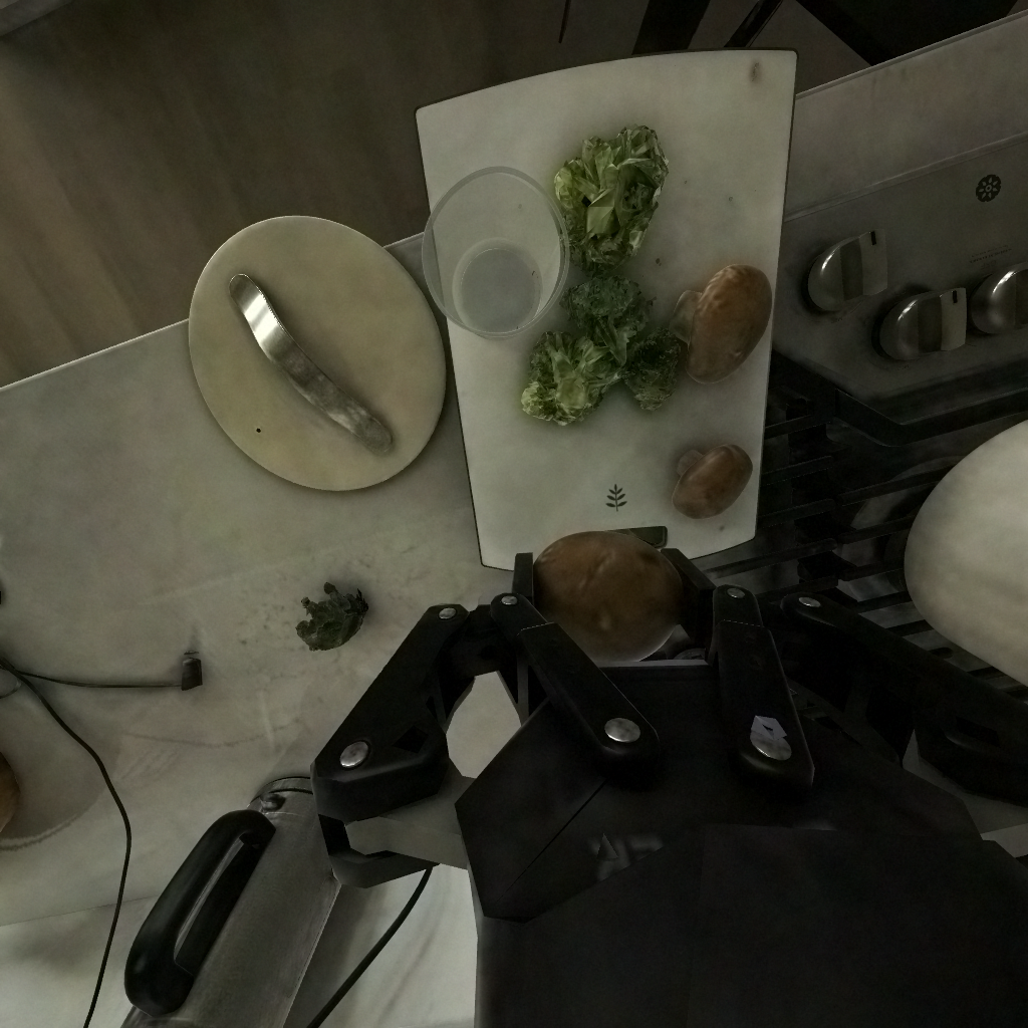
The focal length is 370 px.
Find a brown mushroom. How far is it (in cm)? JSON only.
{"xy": [735, 316], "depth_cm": 19.8}
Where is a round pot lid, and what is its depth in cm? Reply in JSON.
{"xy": [267, 347], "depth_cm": 26.6}
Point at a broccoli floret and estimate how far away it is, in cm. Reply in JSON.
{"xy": [580, 378], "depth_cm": 22.1}
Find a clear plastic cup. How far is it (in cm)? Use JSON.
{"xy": [485, 277], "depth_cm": 23.5}
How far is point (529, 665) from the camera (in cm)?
9.2
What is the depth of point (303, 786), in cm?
44.0
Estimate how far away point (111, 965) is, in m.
0.463
